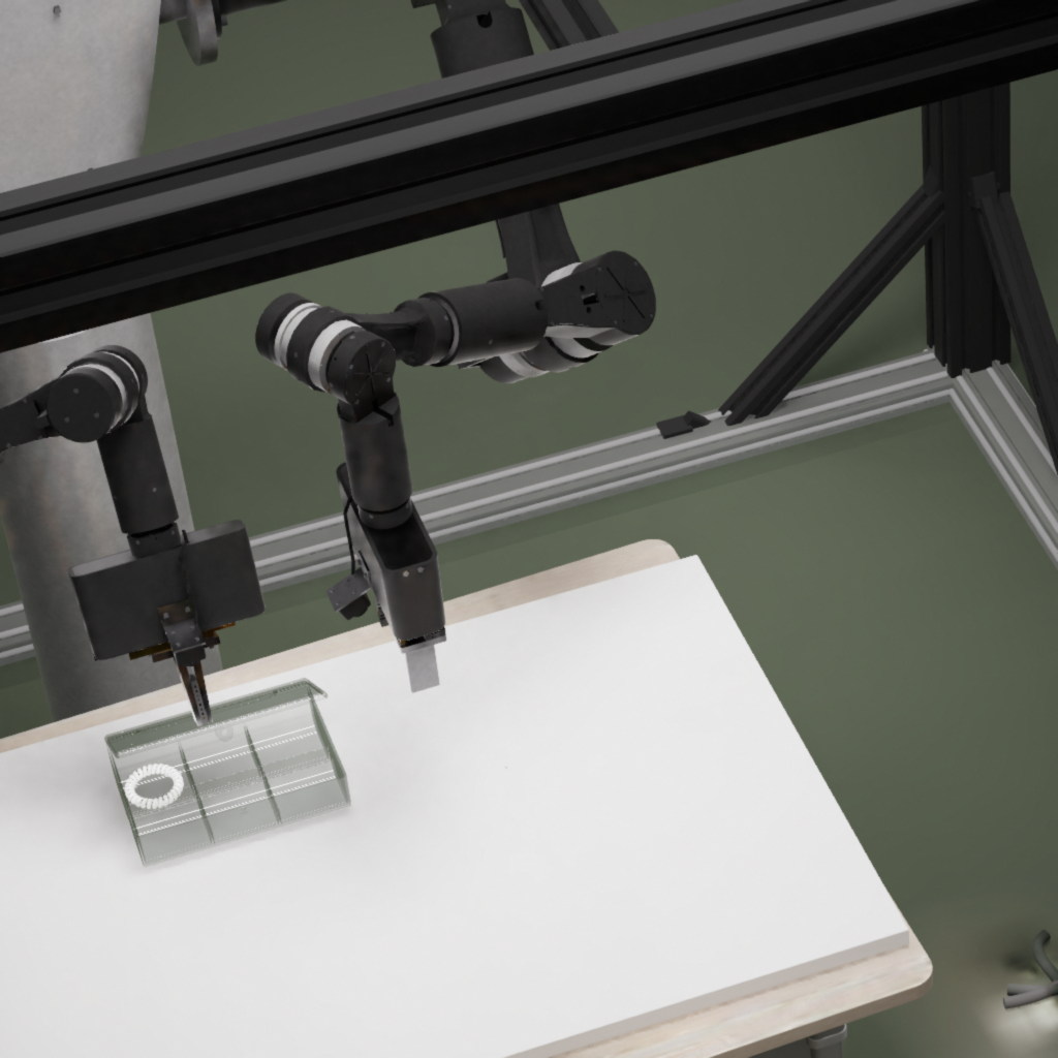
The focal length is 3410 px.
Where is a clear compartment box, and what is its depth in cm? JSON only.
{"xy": [282, 764], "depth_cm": 289.2}
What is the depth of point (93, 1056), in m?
2.692
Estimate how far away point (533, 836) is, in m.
2.831
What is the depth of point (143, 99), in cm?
293.9
